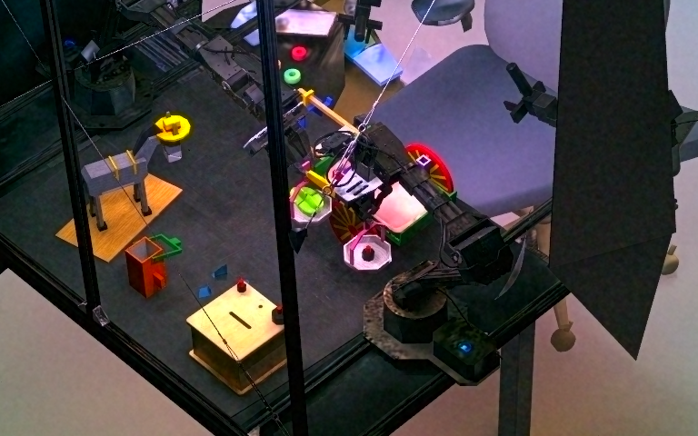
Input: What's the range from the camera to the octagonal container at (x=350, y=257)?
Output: The depth is 4.53 m.
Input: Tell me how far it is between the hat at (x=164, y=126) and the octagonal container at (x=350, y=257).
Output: It's about 0.50 m.
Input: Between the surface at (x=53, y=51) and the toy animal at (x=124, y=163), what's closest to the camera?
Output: The surface at (x=53, y=51), it seems.
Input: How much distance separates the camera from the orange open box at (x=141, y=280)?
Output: Roughly 4.63 m from the viewpoint.
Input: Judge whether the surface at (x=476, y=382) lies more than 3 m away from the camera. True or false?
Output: True
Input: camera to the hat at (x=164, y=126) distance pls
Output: Estimated at 4.72 m.
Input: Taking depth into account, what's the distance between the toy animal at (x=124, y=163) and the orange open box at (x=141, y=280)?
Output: The distance is about 0.26 m.
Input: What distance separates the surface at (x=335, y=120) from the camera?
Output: Roughly 4.82 m.
